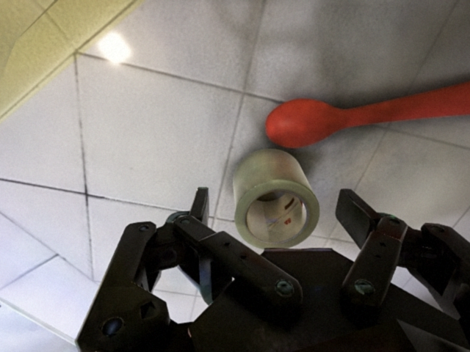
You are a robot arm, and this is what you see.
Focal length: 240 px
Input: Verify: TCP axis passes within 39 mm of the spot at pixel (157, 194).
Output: No.
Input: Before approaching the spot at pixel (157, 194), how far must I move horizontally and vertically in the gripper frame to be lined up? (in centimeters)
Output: Left: 9.1 cm, down: 1.3 cm.
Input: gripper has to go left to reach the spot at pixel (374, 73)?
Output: No.
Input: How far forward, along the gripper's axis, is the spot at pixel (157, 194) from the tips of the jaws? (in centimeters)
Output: ~2.3 cm.
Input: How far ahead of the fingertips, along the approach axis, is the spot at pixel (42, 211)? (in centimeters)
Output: ~2.7 cm.
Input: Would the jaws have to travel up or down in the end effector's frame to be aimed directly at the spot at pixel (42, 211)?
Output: Down.
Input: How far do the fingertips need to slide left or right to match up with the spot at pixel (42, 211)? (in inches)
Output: Left: 7.6 in.
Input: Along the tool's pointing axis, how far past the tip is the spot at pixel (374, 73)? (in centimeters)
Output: ~1.2 cm.
